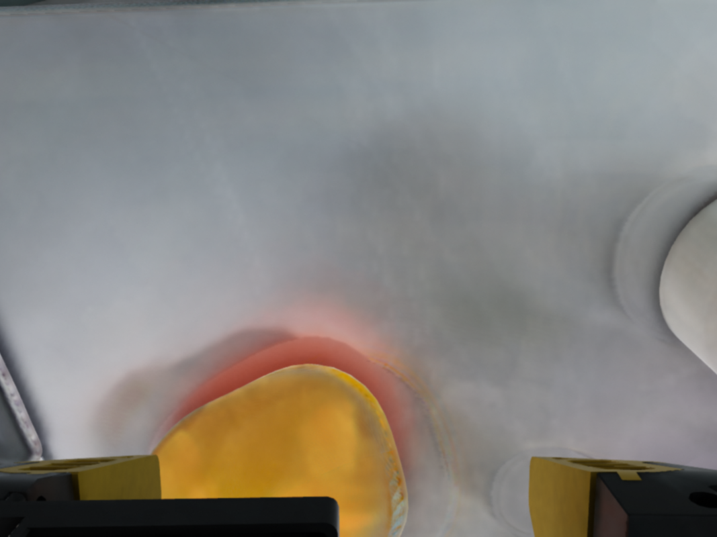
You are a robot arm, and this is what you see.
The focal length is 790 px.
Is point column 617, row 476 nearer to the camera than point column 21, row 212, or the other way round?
point column 617, row 476
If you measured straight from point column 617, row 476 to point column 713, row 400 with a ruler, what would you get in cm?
33.2
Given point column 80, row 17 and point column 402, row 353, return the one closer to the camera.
point column 80, row 17
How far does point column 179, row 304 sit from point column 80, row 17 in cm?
14.8
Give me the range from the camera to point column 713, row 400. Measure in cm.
43.7
